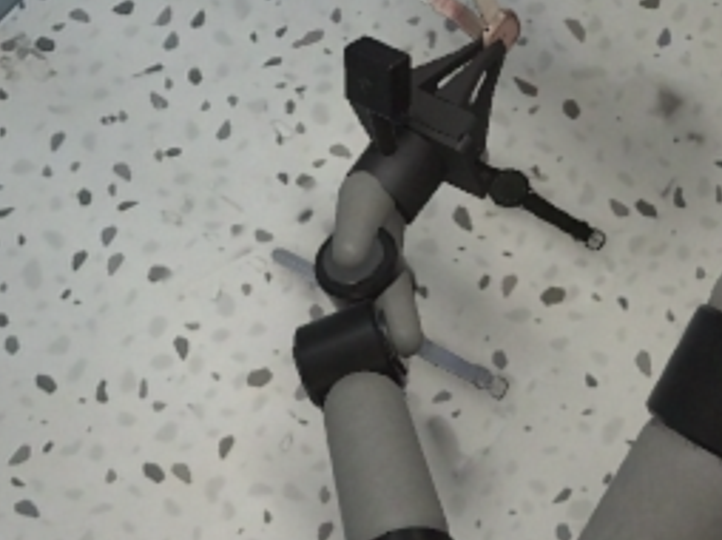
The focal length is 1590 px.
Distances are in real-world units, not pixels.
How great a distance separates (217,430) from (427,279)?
0.211 meters

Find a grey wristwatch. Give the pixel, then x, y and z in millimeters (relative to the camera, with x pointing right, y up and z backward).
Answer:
(442, 353), at (66, -68, -1285)

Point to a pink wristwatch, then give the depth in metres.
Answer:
(501, 27), 1.113 metres

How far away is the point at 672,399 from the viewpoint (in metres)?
0.769

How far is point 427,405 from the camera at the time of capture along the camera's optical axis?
127.6 cm

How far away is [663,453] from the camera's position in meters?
0.768

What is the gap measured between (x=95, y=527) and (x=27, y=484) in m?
0.066

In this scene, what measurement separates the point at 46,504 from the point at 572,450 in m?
0.416

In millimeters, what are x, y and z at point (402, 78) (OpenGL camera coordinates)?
(26, 123, -1012)

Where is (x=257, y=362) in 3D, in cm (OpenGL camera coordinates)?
(-8.4, -7.5, -129.6)

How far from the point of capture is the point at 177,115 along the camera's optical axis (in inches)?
54.43

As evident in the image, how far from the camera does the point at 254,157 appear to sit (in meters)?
1.364

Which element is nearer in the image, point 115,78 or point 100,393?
point 100,393

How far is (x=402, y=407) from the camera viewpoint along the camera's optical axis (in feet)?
3.237

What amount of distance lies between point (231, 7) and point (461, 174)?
418 millimetres

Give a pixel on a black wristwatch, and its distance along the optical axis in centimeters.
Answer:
(515, 183), 133.5 centimeters

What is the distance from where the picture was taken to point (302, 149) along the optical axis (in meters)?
1.365

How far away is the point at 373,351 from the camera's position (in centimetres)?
100.1
